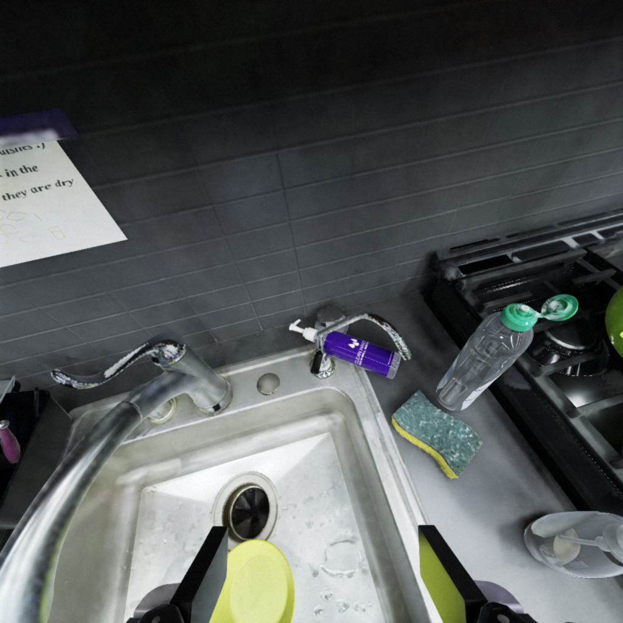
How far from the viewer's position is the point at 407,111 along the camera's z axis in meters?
0.32

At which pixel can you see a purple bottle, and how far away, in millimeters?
(335, 342), 468 millimeters

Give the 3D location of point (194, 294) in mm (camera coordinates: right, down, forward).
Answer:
(-198, -28, 445)

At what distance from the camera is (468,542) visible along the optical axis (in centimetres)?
32.8

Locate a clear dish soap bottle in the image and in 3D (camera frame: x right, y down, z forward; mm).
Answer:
(498, 335), at (204, 26, 285)

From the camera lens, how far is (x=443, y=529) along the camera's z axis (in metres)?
0.34

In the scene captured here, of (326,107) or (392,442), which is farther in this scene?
(392,442)

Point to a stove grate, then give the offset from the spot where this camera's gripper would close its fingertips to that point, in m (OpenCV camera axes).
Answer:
[575, 420], offset (0.320, 0.026, 0.192)

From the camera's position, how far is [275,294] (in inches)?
19.37

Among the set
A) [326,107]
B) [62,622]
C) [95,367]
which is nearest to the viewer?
[326,107]

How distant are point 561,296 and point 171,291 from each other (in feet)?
1.66

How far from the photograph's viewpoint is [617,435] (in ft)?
1.17

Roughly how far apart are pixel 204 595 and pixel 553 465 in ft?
1.53

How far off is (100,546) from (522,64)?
912mm

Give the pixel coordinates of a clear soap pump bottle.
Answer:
[570,535]

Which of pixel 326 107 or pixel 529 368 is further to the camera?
pixel 529 368

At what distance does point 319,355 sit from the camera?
1.444ft

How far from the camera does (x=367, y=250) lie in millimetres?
469

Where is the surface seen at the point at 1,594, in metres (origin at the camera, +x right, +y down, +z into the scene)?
(-0.226, 0.206, 0.191)

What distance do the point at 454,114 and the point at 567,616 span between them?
0.59 meters

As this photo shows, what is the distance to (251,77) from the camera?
0.26 metres
